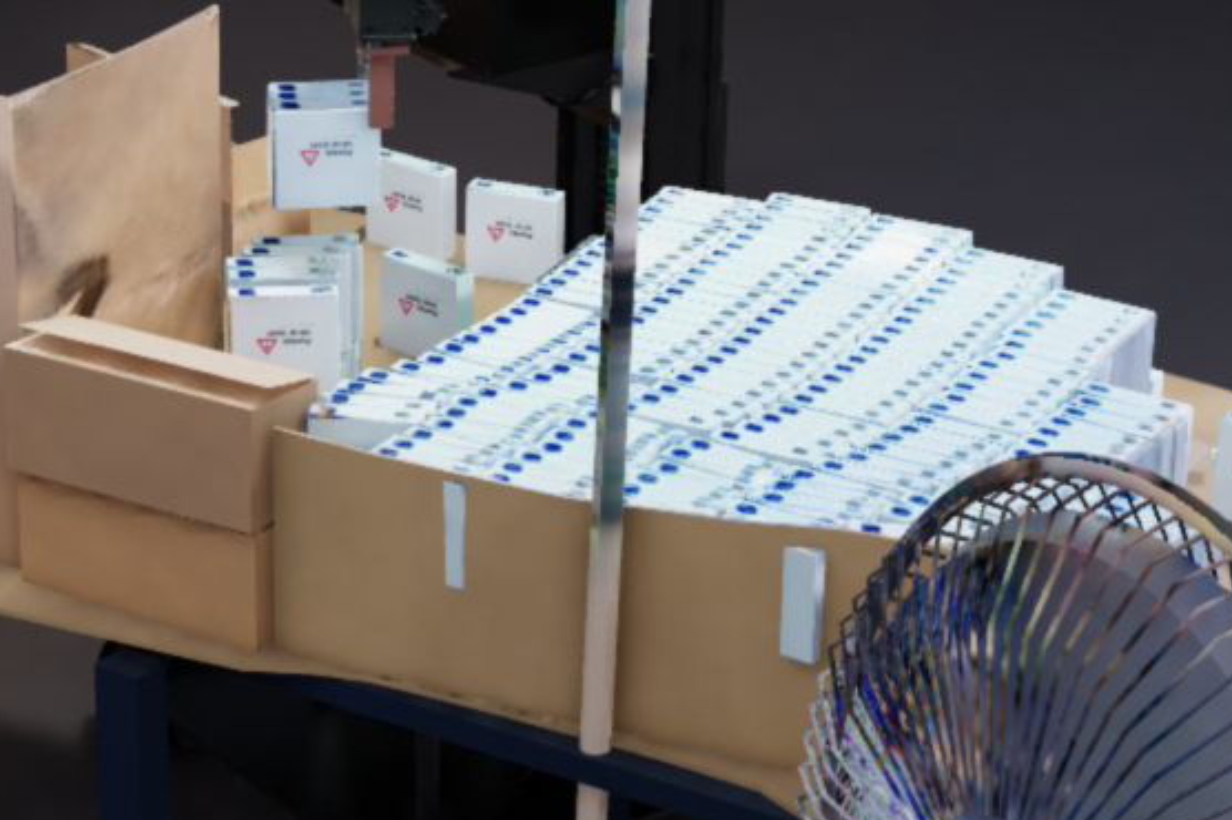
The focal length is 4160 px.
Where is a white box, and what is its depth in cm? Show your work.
Position in the image: (335, 162)
Edges: (270, 154), (378, 154)
Apparent size = 378 − 270 = 108 px
Real size ≈ 8.7 cm
Depth = focal length × real size / apparent size = 4160 × 8.7 / 108 = 335.1 cm
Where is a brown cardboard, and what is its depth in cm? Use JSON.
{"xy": [528, 646], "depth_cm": 294.2}
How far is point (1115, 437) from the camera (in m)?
2.99
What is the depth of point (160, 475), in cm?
301.9
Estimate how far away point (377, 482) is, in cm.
294.9
